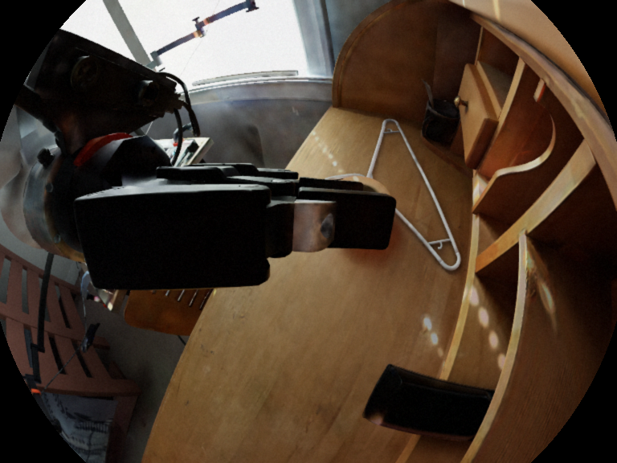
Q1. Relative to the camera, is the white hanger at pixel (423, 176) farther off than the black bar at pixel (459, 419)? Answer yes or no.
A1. yes

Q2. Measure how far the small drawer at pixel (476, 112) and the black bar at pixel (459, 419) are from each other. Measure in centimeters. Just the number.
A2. 32.7

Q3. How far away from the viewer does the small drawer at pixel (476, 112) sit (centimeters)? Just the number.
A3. 19.6

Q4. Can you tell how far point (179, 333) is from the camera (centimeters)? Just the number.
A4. 47.7

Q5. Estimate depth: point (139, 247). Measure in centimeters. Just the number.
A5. 4.4

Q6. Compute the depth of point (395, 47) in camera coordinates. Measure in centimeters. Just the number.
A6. 35.3

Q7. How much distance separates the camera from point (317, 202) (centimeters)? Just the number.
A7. 6.6

